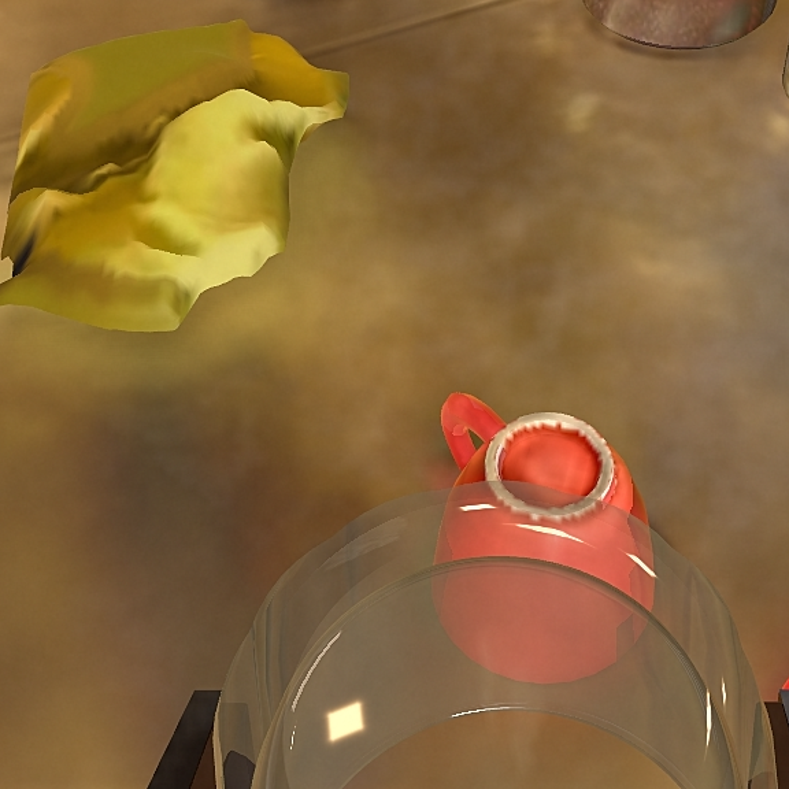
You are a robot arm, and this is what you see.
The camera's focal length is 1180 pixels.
Ignore everything else; how wide is the yellow cloth? No need to be exact. Spell it out.

ten centimetres

distance camera the yellow cloth
No need to be exact. Spell it out.

forty-one centimetres

